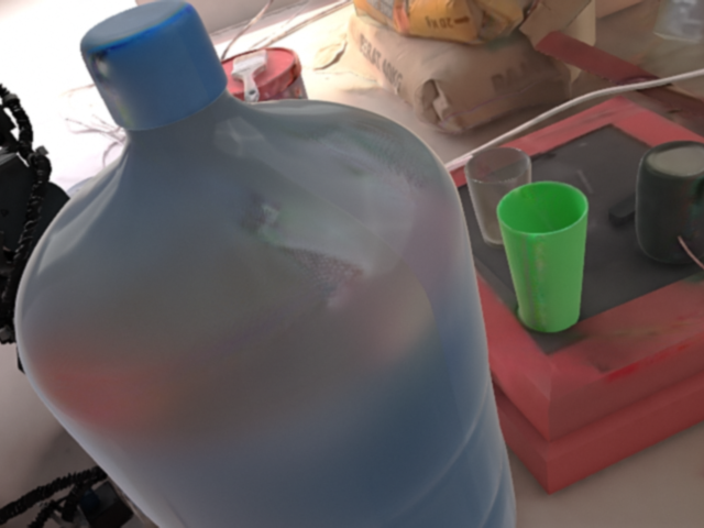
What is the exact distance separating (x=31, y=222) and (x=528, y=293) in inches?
15.43

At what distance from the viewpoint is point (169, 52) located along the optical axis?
28.0 centimetres

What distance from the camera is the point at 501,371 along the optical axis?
58.7cm

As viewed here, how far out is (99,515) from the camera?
51.5 cm

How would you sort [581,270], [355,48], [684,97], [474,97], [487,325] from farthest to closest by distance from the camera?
1. [355,48]
2. [474,97]
3. [684,97]
4. [487,325]
5. [581,270]

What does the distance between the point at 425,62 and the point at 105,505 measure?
839 mm

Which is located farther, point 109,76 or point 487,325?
point 487,325

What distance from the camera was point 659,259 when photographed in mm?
607

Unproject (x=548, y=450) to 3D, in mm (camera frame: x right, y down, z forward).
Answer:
(174, 165, 549)

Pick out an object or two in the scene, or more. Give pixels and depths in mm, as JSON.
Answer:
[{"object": "white cable", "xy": [453, 165], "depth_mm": 804}, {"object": "green plastic cup", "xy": [560, 228], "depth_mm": 566}, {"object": "blue water jug", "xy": [356, 349], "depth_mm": 278}, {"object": "brown sack", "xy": [501, 77], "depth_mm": 1048}, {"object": "dark speaker", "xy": [673, 183], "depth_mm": 545}]

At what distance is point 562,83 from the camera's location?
1.081 meters

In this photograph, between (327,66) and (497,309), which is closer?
(497,309)

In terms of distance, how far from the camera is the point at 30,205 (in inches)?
16.07

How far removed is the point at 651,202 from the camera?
57.1 centimetres

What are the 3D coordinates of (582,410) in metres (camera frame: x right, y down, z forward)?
(0.201, 0.128, 0.540)

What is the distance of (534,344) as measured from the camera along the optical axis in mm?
574

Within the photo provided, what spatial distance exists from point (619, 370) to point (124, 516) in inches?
17.14

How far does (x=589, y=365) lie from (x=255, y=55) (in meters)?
0.803
